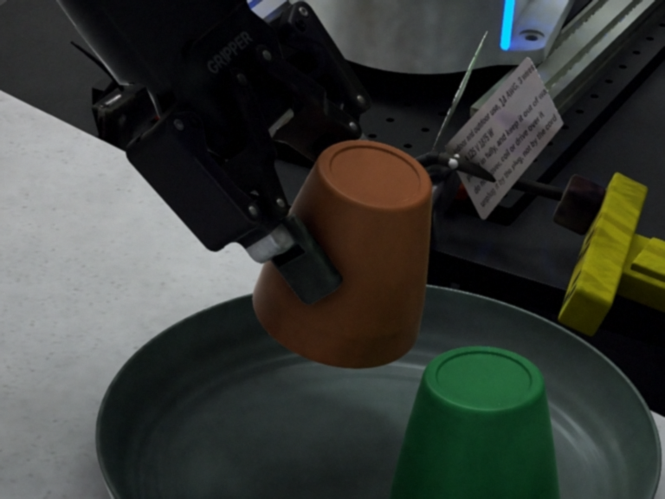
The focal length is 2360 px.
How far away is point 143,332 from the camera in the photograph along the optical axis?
117.1 centimetres

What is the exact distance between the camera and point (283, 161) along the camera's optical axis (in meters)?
1.489

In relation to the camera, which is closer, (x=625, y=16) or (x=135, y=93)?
(x=135, y=93)

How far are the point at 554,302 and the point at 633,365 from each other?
101.4cm

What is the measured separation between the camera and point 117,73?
1014mm

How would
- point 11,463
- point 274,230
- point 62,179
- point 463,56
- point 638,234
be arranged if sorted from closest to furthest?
point 274,230 → point 11,463 → point 62,179 → point 638,234 → point 463,56

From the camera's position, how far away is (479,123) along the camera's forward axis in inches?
53.91

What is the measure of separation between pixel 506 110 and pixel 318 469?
0.355 metres

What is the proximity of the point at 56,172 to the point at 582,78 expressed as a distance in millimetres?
402

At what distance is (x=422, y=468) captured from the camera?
0.995 metres

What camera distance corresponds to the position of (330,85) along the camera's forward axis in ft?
3.566

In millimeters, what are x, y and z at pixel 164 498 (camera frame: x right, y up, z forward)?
(-74, -110, 1045)

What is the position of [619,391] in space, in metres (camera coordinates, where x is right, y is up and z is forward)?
(0.132, -0.065, 1.088)

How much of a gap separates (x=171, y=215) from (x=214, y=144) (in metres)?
0.259

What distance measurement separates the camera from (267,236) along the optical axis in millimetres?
998

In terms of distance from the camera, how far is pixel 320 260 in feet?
3.312

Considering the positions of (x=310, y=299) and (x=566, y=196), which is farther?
(x=566, y=196)
